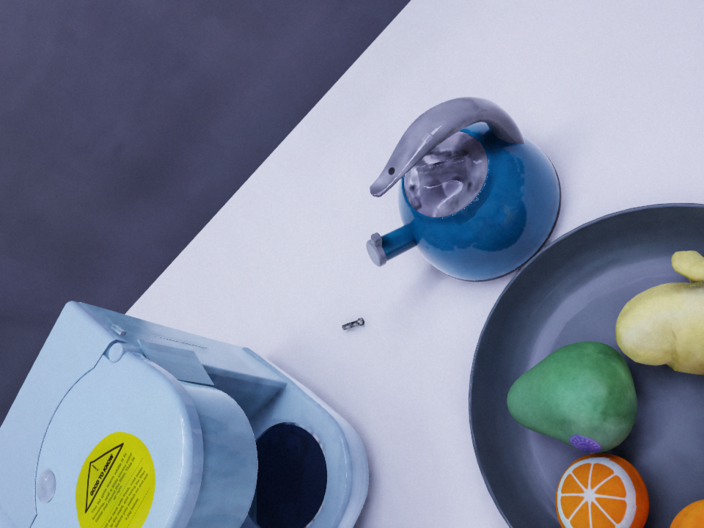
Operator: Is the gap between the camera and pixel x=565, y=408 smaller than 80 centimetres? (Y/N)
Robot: Y
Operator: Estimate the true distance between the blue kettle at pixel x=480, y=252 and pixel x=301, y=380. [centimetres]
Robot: 21.0
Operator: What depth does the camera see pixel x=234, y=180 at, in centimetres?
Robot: 133.3
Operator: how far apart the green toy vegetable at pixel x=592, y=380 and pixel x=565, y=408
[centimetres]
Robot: 2.4
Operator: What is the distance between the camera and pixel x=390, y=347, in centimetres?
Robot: 58.5
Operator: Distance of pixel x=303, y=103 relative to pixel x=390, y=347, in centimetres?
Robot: 80.8
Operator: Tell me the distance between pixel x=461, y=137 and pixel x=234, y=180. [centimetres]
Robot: 87.7
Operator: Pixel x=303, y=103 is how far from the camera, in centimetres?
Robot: 129.9
